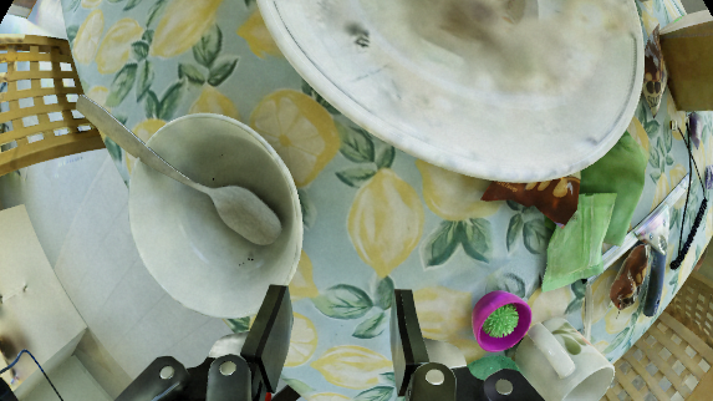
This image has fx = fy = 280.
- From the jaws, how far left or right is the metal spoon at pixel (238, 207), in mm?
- Left by 91 millimeters
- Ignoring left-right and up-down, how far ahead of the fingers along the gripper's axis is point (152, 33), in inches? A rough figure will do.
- 7 inches
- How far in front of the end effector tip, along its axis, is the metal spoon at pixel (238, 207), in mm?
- 114 millimeters
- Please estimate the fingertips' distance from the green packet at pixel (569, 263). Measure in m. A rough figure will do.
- 0.24 meters
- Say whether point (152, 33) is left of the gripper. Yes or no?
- Yes
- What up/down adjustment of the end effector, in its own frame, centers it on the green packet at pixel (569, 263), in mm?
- Down by 56 millimeters
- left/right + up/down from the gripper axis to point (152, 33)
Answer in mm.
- Left by 208 millimeters / up by 174 millimeters
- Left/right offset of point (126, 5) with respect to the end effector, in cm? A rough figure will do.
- Left by 27 centimeters
